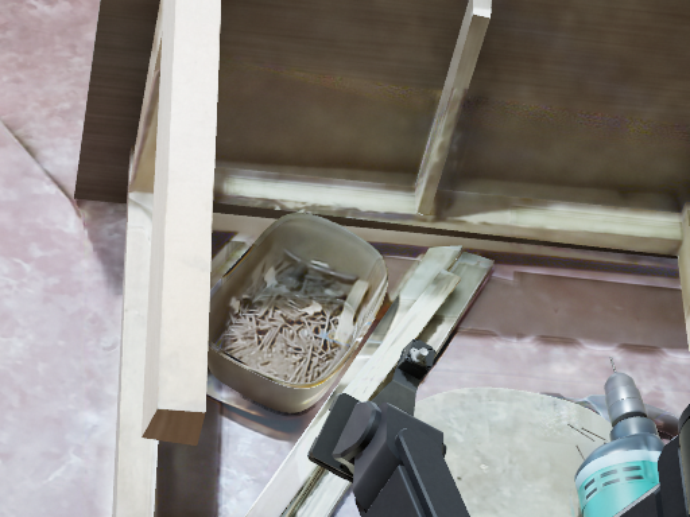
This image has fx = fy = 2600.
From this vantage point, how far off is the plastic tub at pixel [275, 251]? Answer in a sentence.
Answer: In this image, the depth of the plastic tub at pixel [275, 251] is roughly 2.70 metres.
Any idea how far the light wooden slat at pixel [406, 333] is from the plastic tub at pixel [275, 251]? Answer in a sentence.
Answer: The estimated distance from the plastic tub at pixel [275, 251] to the light wooden slat at pixel [406, 333] is 0.16 metres.
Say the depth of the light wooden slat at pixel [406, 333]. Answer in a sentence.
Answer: Along the camera's viewing axis, the light wooden slat at pixel [406, 333] is 2.67 metres out.
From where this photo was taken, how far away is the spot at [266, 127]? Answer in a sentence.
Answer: The camera sees the spot at [266, 127] at a depth of 2.68 metres.
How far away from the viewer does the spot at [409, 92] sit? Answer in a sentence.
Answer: From where the picture was taken, the spot at [409, 92] is about 2.64 metres away.
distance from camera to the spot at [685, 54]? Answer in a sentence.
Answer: The z-distance from the camera to the spot at [685, 54] is 2.59 metres.
